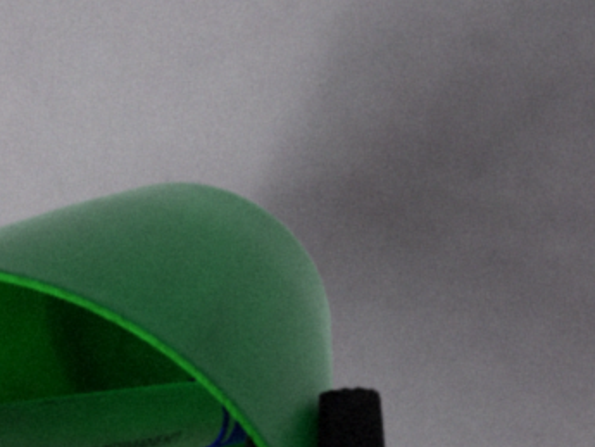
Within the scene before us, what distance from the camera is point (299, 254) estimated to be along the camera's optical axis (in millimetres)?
169

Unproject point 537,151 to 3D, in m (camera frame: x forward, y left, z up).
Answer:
(0.218, -0.053, 0.016)

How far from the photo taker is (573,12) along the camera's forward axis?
0.207 meters

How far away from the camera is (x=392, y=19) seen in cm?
21.5

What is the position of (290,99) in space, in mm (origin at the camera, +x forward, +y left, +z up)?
(225, 1, 28)

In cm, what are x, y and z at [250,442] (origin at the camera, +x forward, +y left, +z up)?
(12.0, 0.6, -2.6)

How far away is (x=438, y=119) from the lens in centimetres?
22.0

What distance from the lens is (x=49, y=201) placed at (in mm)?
245

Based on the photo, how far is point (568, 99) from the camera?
0.213m

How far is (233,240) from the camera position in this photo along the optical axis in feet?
0.477

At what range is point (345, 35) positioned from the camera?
0.715 feet

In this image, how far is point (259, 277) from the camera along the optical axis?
5.50 inches
